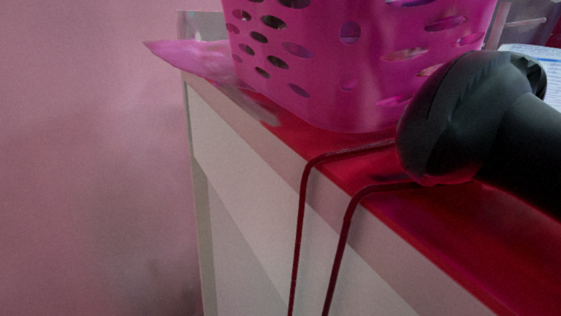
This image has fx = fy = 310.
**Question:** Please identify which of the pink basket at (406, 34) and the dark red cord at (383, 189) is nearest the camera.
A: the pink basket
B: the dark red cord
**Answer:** B

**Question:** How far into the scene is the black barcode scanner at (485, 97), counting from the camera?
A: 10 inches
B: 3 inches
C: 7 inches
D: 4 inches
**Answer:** D

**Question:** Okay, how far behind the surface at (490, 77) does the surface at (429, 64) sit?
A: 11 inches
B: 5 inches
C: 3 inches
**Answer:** C

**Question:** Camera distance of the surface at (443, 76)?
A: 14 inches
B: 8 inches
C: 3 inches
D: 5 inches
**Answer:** D

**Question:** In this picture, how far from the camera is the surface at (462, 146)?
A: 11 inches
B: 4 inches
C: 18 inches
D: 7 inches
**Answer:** B

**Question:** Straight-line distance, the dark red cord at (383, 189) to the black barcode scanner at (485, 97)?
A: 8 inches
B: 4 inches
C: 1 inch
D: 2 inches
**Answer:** D

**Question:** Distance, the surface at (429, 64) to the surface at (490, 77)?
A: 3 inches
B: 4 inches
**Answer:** A

